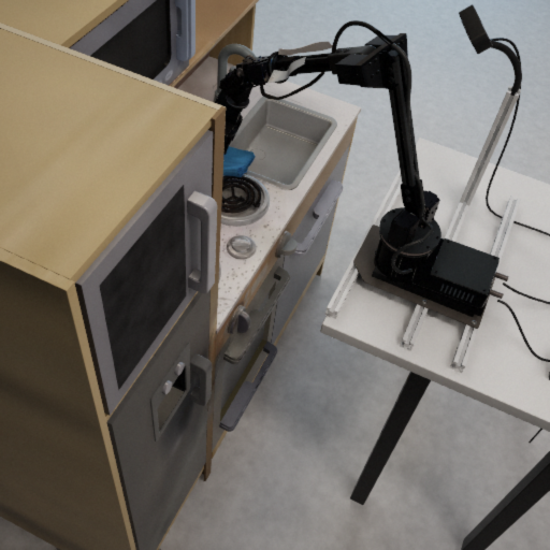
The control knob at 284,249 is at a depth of 1.30 m.
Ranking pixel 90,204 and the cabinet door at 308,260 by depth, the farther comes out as the cabinet door at 308,260.
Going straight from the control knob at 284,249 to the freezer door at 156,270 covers 0.56 m.
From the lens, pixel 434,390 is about 1.78 m away.
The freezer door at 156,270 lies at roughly 0.76 m from the camera.
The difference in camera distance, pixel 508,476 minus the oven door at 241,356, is 0.41 m.
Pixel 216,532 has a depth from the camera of 1.50 m.
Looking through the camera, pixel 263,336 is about 1.59 m away.
